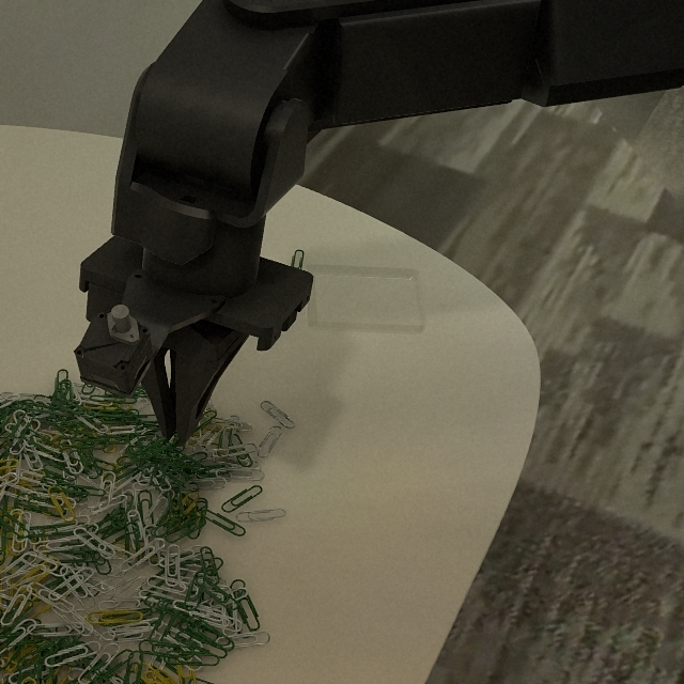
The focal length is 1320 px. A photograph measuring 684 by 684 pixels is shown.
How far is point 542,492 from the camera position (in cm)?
162.1

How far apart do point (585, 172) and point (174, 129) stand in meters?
1.662

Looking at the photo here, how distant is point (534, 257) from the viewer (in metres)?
1.984

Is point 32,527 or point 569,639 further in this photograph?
point 569,639

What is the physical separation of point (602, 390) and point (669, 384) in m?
0.099

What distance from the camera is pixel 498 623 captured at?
1464mm

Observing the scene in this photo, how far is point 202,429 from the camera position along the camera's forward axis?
0.802 m

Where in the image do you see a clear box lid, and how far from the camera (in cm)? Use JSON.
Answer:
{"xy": [404, 313], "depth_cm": 90.5}

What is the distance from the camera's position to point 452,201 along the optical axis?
81.61 inches

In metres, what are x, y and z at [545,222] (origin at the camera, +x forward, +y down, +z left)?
(2.054, -0.185, -0.317)

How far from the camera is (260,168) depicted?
1.979 ft

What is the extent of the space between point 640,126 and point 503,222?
0.420 meters

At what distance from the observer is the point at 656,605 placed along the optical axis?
4.940ft

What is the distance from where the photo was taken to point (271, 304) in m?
0.641

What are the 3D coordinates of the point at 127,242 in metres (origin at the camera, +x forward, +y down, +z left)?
(0.669, -0.051, 0.108)

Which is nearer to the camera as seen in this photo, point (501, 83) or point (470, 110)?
point (501, 83)

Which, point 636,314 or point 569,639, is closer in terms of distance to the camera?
point 569,639

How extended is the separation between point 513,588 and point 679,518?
249 mm
